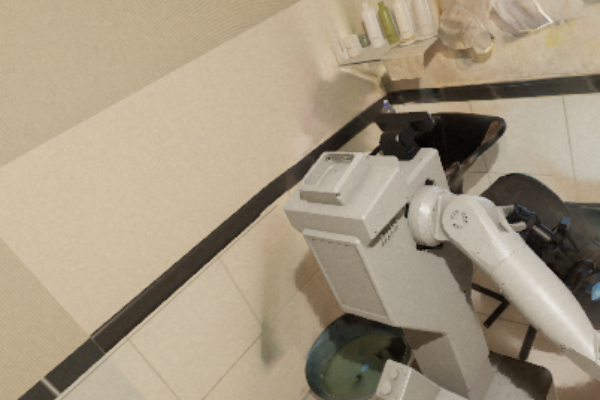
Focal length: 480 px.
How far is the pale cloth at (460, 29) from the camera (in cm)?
196.9
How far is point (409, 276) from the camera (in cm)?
121.6
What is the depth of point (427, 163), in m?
1.247
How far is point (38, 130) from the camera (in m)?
1.379
